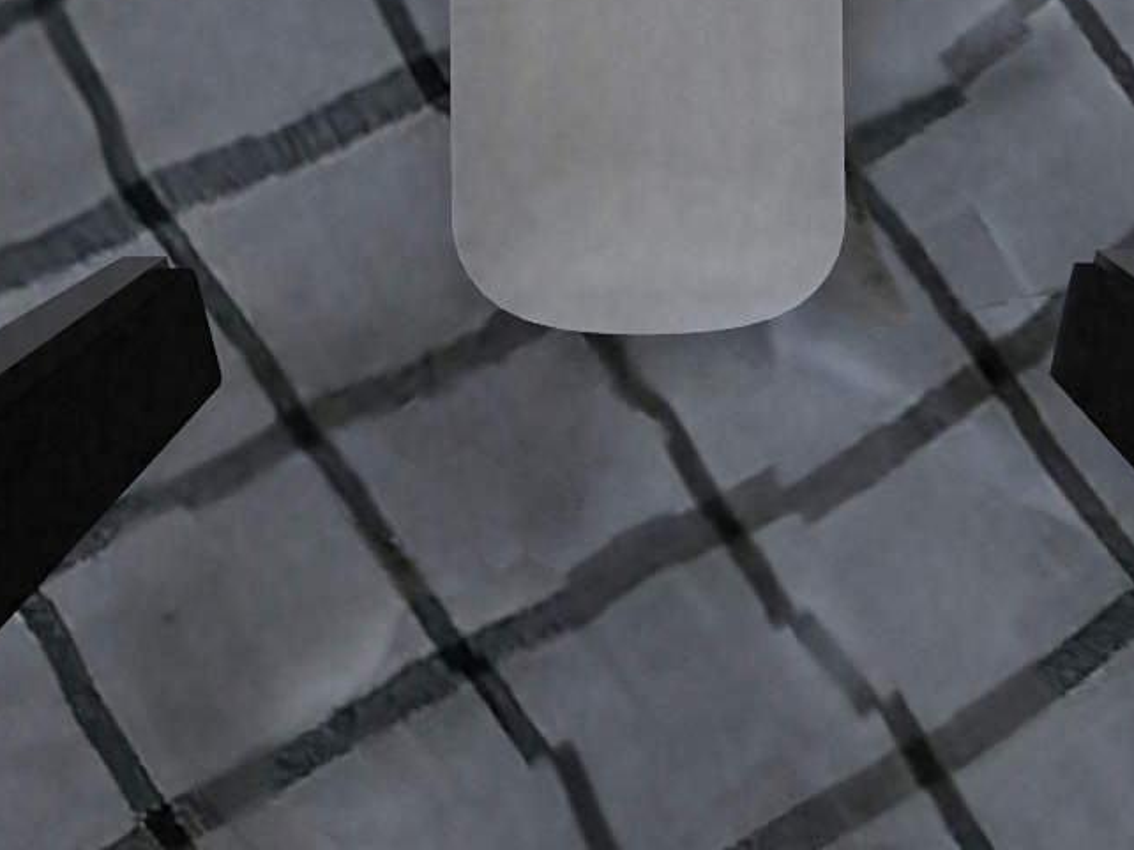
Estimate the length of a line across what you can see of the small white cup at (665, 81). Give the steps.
Real span ~ 5.9 cm
Endpoints: (450, 84), (842, 80)
Span in the image = sqrt((842 - 450)**2 + (84 - 80)**2) = 392 px
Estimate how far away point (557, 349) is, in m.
0.17
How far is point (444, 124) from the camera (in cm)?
18.0
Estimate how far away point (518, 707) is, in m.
0.16
